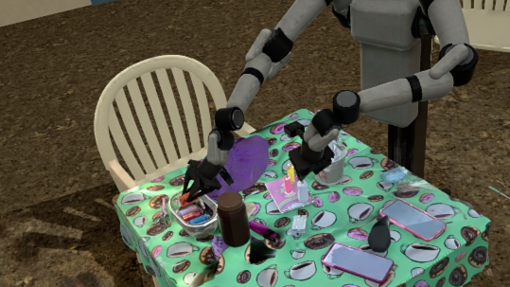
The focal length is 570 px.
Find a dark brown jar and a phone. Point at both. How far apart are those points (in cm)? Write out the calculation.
Dark brown jar: pixel (237, 224), depth ≈ 146.9 cm
Phone: pixel (417, 222), depth ≈ 149.3 cm
Offset in the image plane ≈ 47.0 cm
Depth offset = 149.3 - 146.9 = 2.4 cm
Straight-line distance = √(offset in the image plane² + depth offset²) = √(47.0² + 2.4²) = 47.1 cm
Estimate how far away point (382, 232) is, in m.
1.449
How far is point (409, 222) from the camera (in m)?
1.498
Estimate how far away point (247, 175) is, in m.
1.767
